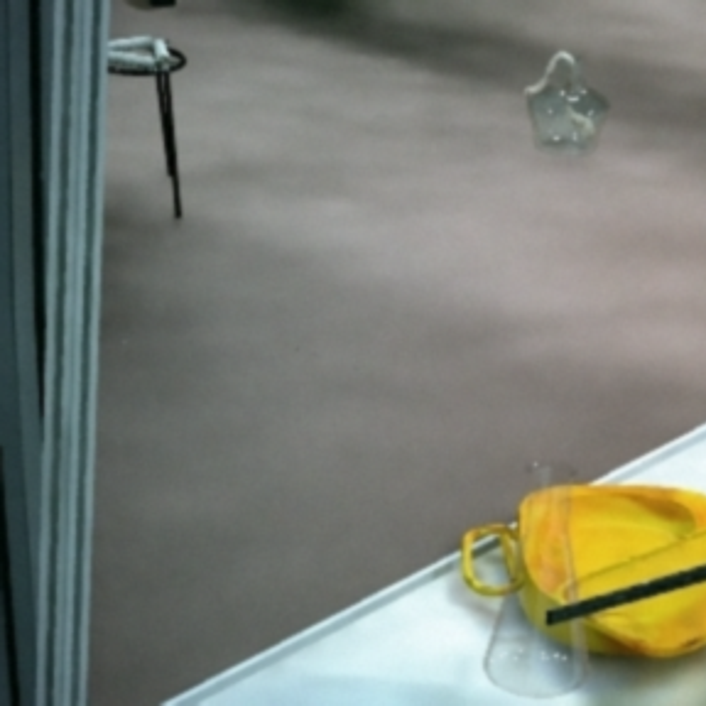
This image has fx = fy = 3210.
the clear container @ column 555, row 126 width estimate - 0.08 m
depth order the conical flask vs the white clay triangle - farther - the white clay triangle
